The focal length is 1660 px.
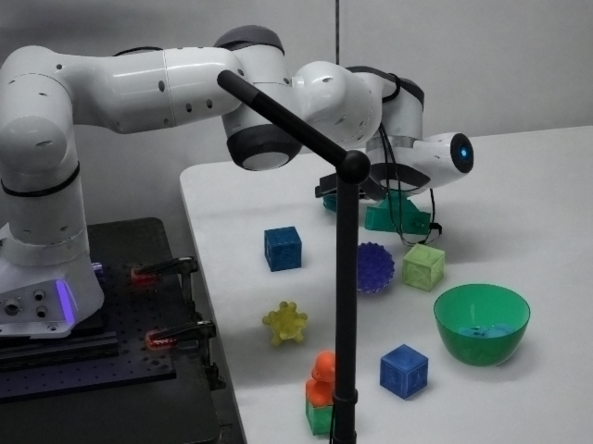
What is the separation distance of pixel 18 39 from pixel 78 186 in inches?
26.28

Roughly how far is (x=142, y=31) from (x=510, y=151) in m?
0.750

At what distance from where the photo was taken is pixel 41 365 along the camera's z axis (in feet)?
7.986

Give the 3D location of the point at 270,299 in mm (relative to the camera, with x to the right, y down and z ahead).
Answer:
(-44, 130, 2784)

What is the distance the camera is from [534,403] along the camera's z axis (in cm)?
253.9

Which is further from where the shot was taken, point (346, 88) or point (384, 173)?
point (384, 173)

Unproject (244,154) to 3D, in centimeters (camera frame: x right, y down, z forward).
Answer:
(-7.5, -9.6, 237.0)

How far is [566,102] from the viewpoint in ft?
10.656

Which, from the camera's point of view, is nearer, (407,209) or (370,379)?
(370,379)

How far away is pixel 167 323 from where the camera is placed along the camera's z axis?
254.5 centimetres

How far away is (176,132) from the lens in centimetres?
312.6

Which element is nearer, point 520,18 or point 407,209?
point 407,209

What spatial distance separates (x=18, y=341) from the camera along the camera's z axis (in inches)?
95.79

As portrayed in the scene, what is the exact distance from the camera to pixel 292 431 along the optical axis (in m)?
2.489

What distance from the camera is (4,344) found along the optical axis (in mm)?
2431

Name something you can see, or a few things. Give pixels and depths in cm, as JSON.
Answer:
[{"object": "light green block", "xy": [430, 272], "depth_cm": 277.3}, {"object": "blue cube", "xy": [410, 371], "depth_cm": 253.0}, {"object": "dark blue block", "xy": [288, 252], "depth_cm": 284.2}, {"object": "yellow spiky toy", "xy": [283, 326], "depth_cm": 264.6}, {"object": "green bowl", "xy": [500, 303], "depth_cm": 266.6}]

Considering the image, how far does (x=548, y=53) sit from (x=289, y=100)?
94.0cm

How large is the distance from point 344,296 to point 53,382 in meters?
0.661
